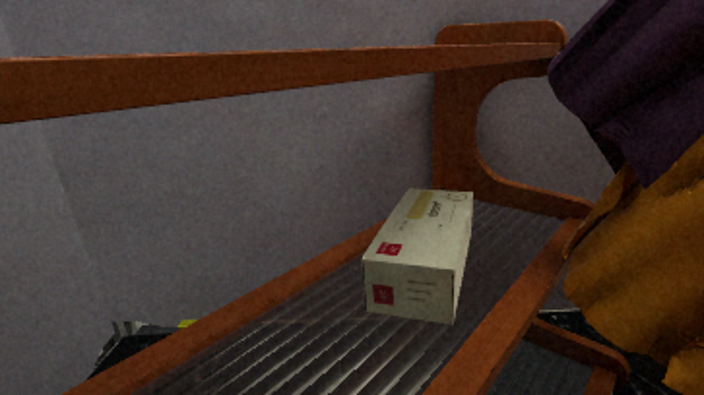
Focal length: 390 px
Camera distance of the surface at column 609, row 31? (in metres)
approx. 0.18 m
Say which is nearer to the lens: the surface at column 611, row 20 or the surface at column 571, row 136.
the surface at column 611, row 20
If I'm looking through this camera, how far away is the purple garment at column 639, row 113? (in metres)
approx. 0.19 m
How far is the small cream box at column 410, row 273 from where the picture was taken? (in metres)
approx. 0.20 m
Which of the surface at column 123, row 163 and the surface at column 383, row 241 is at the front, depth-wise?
the surface at column 383, row 241
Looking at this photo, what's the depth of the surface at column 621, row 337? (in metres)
approx. 0.18 m
